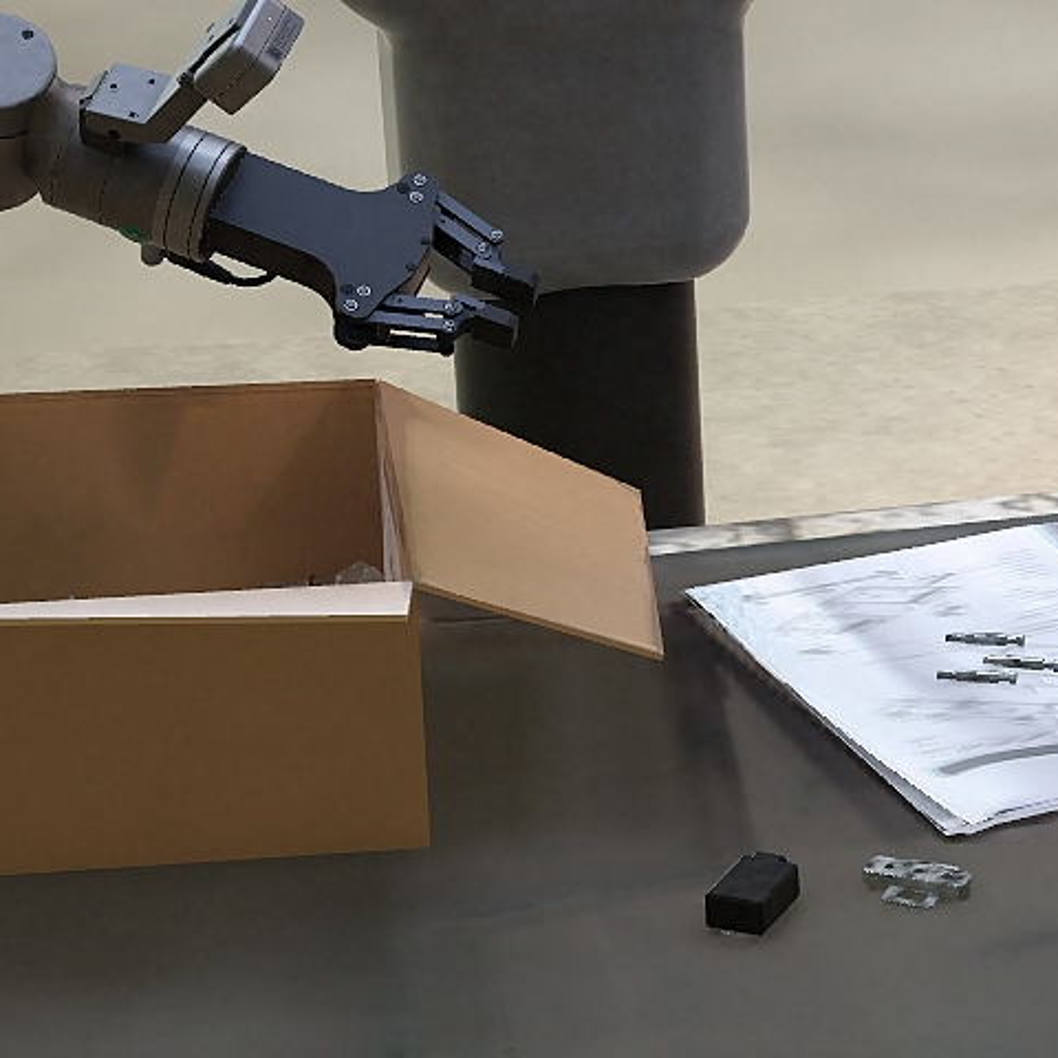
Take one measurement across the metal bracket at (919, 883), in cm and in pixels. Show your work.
Actual size: about 4.6 cm
Endpoints: (862, 874), (958, 890)
Size in the image = sqrt((958 - 862)^2 + (890 - 874)^2) = 97 px
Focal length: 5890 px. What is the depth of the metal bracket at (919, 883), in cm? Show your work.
Distance = focal length * actual size / size in the image = 5890 * 4.6 / 97 = 279.3 cm
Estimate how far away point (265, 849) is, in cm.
267.2
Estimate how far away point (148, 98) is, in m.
2.637
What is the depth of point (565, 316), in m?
3.051
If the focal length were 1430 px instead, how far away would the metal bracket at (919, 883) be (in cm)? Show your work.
Distance = focal length * actual size / size in the image = 1430 * 4.6 / 97 = 67.8 cm
